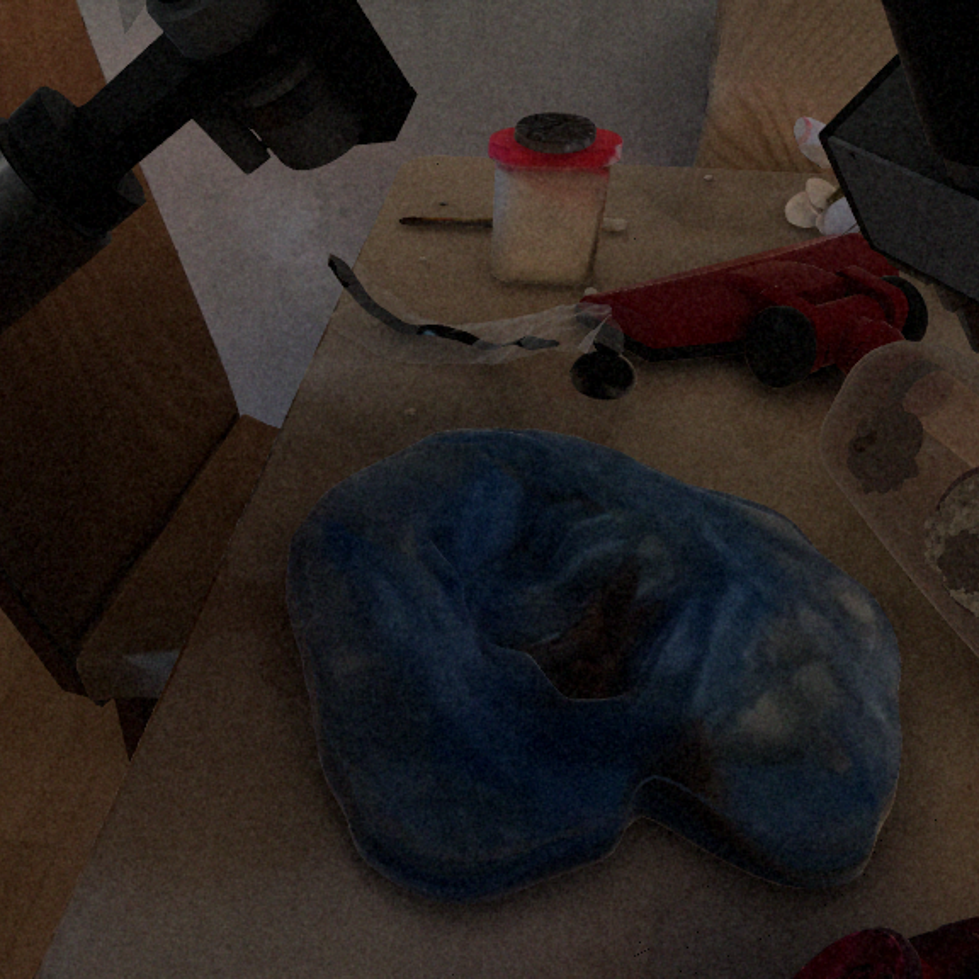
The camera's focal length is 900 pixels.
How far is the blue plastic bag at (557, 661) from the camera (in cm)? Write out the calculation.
Physical size ≈ 28.0 cm
Opposite edges: (304, 673), (897, 647)
Size in the image = √((897 - 304)² + (673 - 647)²) = 594 px
Distance from the camera = focal length · physical size / size in the image = 900 · 28.0 / 594 = 42.4 cm
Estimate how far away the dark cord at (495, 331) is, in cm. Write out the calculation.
Physical size ≈ 26.2 cm
Opposite edges: (287, 286), (628, 360)
Size in the image = √((628 - 287)² + (360 - 286)²) = 349 px
Distance from the camera = focal length · physical size / size in the image = 900 · 26.2 / 349 = 67.6 cm
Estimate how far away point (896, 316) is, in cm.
62.0
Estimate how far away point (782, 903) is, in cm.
37.0
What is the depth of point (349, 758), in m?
0.380
